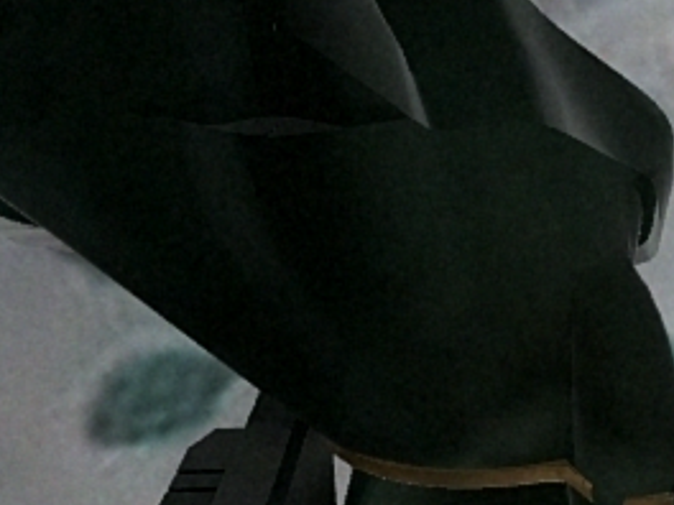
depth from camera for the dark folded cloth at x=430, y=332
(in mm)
~127 mm
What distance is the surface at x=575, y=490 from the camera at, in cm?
~13.0 cm
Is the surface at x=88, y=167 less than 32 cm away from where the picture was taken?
yes
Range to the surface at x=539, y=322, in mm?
~130 mm
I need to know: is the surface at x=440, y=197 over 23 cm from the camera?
no
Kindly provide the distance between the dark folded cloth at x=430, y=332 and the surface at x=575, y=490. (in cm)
~2.1 cm
